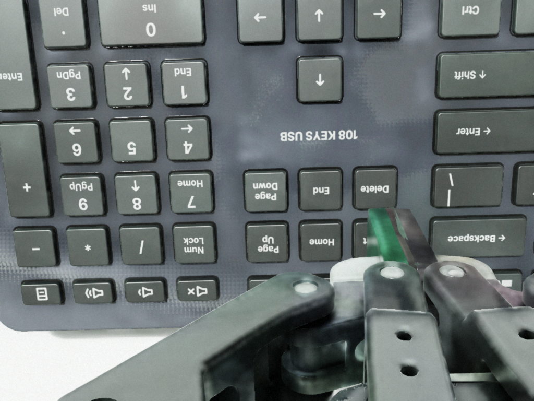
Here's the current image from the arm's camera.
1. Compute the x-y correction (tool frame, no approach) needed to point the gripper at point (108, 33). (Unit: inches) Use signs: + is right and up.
(-3.4, 2.0)
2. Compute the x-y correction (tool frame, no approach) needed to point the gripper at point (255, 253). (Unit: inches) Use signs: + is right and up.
(-1.5, -1.0)
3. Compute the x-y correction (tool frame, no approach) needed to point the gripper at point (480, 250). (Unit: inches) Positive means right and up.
(1.7, -0.9)
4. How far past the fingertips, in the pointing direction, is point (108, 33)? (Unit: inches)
2.0
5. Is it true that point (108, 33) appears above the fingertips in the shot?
yes
